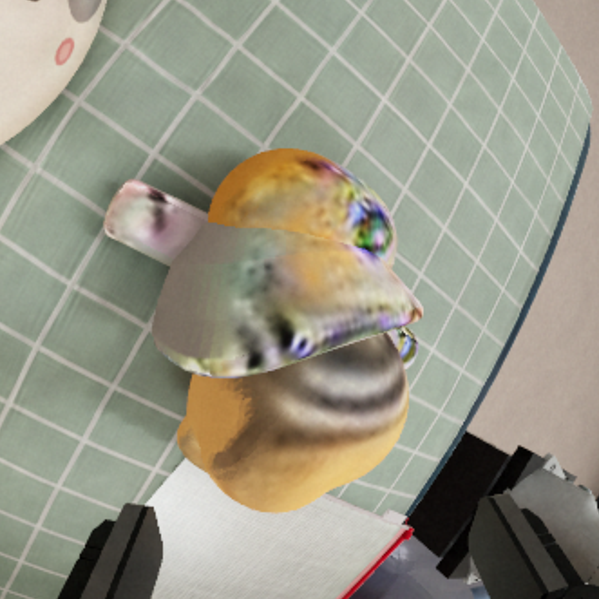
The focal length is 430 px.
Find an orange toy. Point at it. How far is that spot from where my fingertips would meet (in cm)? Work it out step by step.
Where the fingertips would meet: at (318, 520), depth: about 9.9 cm
Orange toy: at (274, 243), depth: about 15.3 cm
Forward = object depth - fingertip depth = 15.3 - 9.9 = 5.4 cm
Right of the fingertips: about -1.3 cm
Down from the fingertips: about -7.5 cm
Straight-line distance = sqrt(forward^2 + right^2 + down^2) = sqrt(5.4^2 + (-1.3)^2 + (-7.5)^2) = 9.3 cm
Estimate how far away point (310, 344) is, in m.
0.14
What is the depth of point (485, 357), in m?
0.34
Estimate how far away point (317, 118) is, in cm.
24.5
